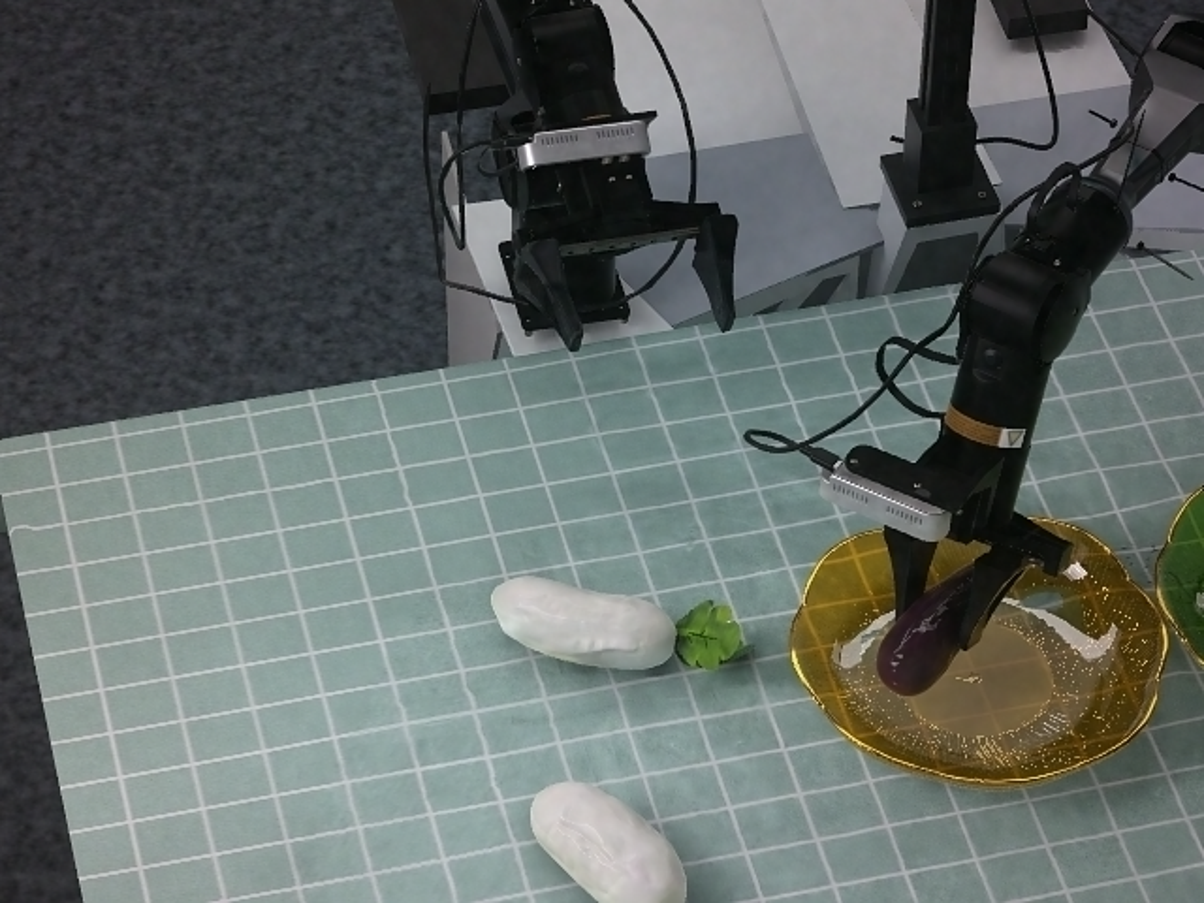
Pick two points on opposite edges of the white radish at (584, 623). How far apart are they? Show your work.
Physical span ≈ 17.4 cm
Endpoints: (494, 611), (753, 647)
Span in the image = √((753 - 494)² + (647 - 611)²) = 261 px
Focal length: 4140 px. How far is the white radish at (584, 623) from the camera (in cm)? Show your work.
Depth = focal length × physical span / span in the image = 4140 × 17.4 / 261 = 276.0 cm
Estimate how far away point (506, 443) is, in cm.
291.6
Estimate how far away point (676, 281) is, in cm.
305.3
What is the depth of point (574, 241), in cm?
281.8
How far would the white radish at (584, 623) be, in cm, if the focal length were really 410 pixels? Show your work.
Depth = focal length × physical span / span in the image = 410 × 17.4 / 261 = 27.3 cm
